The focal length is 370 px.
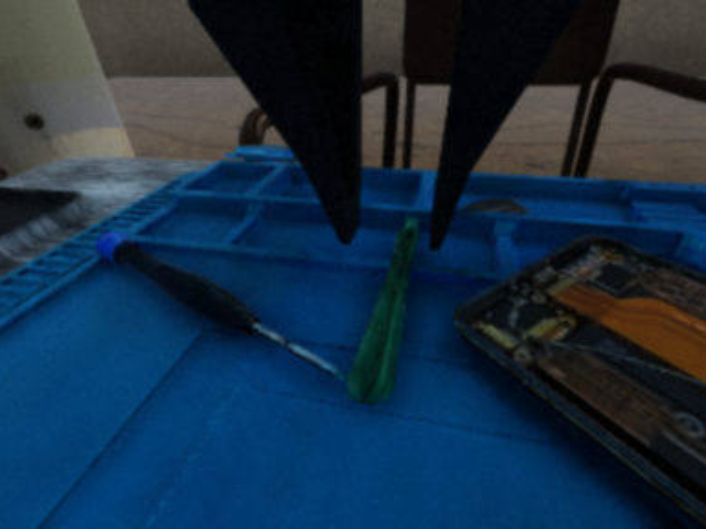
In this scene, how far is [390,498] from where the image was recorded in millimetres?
74

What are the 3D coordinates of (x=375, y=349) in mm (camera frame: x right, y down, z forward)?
(6, 23, 99)

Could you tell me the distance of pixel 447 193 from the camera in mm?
99

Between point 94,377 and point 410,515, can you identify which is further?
point 94,377

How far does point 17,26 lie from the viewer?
1.011m

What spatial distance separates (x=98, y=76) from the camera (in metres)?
1.263

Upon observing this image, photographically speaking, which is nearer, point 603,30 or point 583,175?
point 603,30

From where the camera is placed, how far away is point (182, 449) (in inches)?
3.36

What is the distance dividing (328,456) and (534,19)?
9.4cm

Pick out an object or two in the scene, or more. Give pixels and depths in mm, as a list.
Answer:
- black screwdriver [228,307]: 112 mm

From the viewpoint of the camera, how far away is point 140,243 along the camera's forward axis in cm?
15.8

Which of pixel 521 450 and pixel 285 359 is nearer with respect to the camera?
pixel 521 450

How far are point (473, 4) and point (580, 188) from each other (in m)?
0.147

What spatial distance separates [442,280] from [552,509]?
73 millimetres

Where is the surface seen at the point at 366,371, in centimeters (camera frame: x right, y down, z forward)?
(0.4, 2.8, 9.7)

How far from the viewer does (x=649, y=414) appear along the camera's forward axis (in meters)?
0.075

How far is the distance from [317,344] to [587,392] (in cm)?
6.9

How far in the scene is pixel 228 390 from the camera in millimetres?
98
